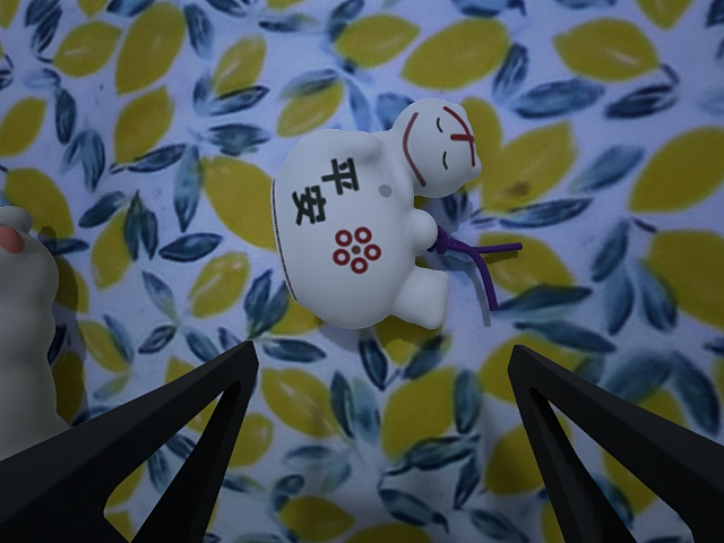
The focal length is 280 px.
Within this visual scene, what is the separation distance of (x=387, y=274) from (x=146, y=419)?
9.9 cm

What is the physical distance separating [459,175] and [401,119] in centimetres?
4.0

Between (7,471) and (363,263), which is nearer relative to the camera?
(7,471)

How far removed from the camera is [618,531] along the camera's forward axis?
0.072m

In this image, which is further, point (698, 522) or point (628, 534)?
point (628, 534)

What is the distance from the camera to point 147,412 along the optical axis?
0.063 meters

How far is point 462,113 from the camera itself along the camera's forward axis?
0.133 metres

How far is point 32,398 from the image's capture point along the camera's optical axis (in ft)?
0.601

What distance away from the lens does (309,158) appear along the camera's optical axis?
0.131 m

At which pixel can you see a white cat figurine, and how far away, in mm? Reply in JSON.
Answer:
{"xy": [346, 226], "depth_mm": 126}

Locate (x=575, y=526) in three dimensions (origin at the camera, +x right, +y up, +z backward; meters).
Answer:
(0.056, -0.067, -0.074)

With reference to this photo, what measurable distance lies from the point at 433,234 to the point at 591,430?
0.305 feet

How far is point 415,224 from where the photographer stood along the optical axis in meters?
0.136

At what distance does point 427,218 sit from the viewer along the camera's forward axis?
0.448 ft

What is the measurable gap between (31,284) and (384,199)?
0.247 meters

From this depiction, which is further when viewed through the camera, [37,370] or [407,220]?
[37,370]

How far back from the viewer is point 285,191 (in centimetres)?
13.4

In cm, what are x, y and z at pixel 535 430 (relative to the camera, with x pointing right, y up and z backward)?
(5.6, -5.1, -9.0)
